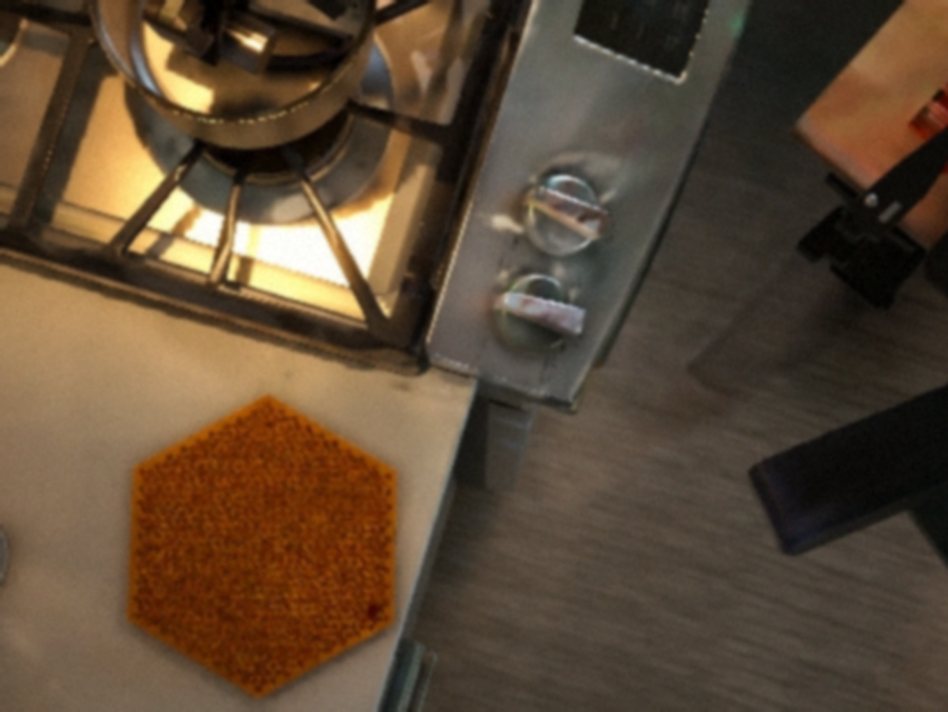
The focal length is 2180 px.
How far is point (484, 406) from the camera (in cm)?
159.2
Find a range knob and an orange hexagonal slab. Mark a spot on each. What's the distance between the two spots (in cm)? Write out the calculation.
Range knob: pixel (541, 328), depth ≈ 140.9 cm
Orange hexagonal slab: pixel (292, 537), depth ≈ 140.5 cm
Offset across the image ≈ 20.9 cm
Depth offset = 140.9 − 140.5 = 0.4 cm
Distance = √(offset across the image² + depth offset²) = √(20.9² + 0.4²) = 20.9 cm
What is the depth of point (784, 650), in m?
2.306
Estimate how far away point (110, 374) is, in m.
1.419
